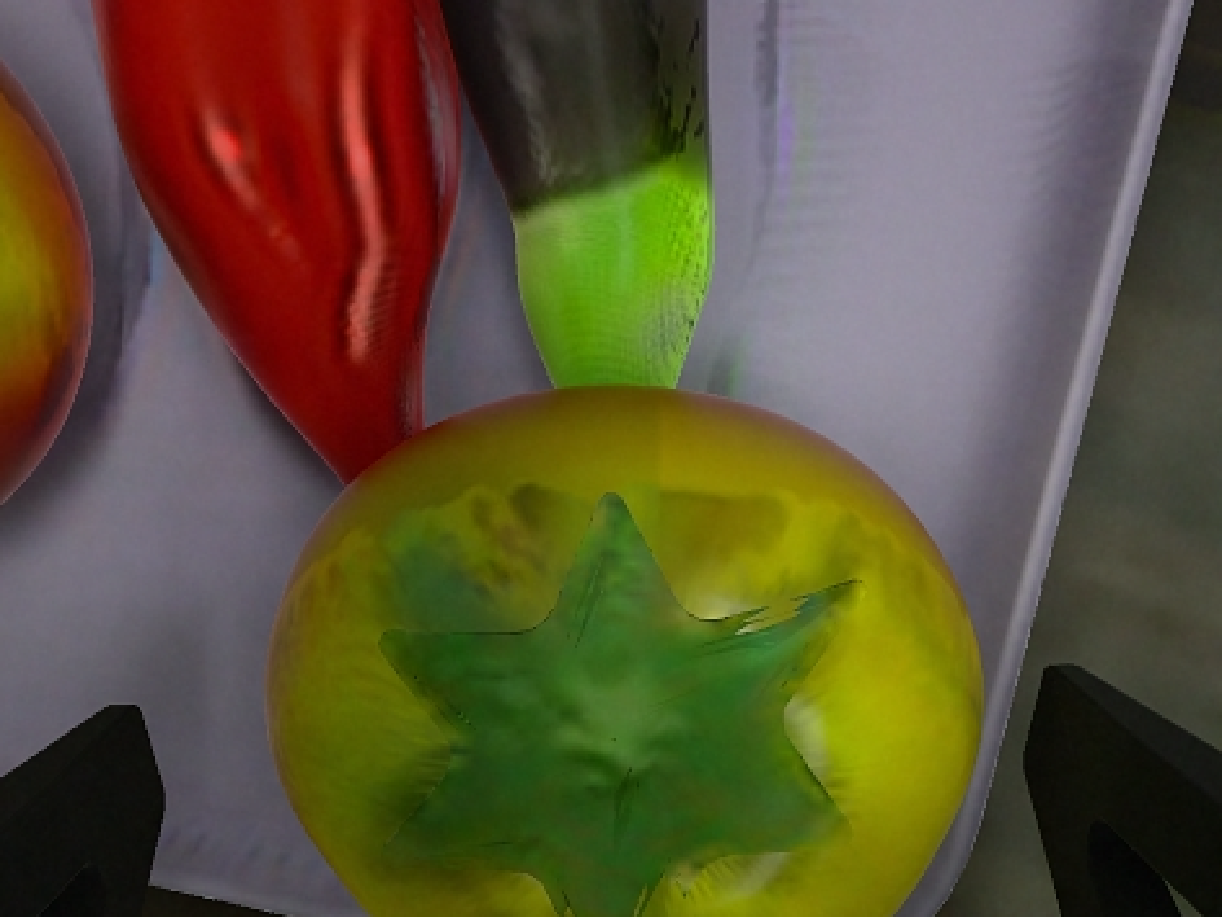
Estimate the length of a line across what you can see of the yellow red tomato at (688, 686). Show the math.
Physical size ≈ 6.7 cm
Endpoints: (264, 686), (983, 686)
Apparent size = 983 − 264 = 719 px
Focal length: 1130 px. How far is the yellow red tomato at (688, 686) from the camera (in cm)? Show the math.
Distance from the camera = focal length × physical size / apparent size = 1130 × 6.7 / 719 = 10.5 cm
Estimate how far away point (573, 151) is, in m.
0.124
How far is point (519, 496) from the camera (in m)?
0.102
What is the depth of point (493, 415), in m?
0.115
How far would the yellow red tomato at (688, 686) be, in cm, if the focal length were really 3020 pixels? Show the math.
Distance from the camera = focal length × physical size / apparent size = 3020 × 6.7 / 719 = 28.1 cm
